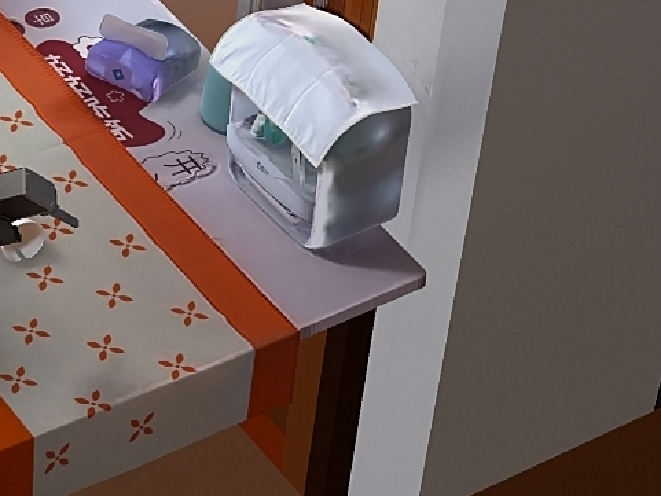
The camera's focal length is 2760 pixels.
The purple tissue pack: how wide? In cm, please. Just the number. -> 17
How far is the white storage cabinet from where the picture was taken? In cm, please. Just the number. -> 428
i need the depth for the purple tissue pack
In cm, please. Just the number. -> 467
